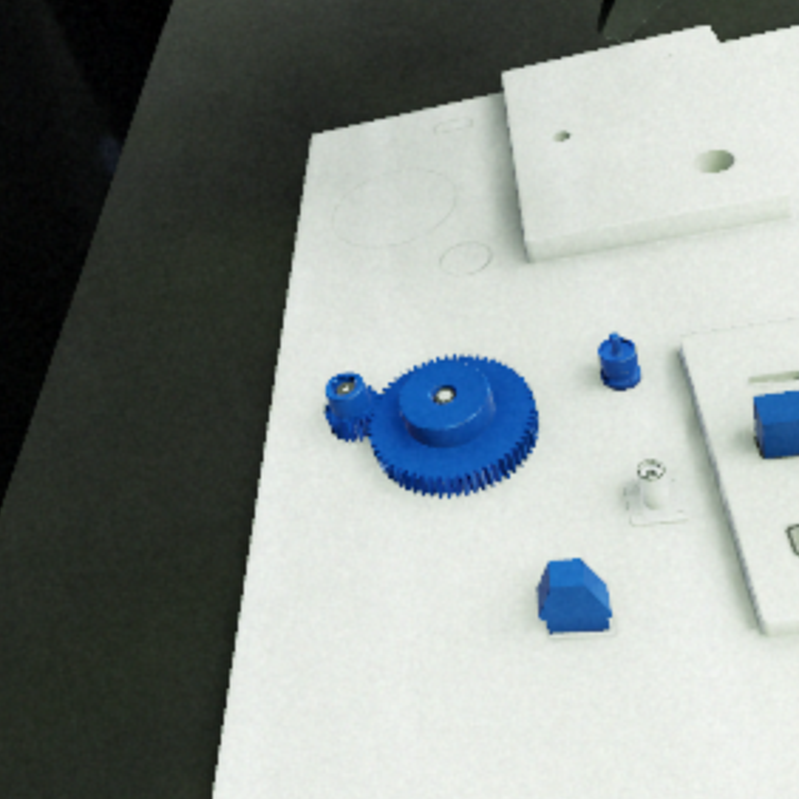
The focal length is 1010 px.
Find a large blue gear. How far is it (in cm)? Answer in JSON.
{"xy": [466, 454], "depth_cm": 35.5}
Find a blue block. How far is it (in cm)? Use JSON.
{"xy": [797, 420], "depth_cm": 30.5}
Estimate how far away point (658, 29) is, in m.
0.57
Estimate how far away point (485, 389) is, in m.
0.36
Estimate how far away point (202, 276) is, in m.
0.52
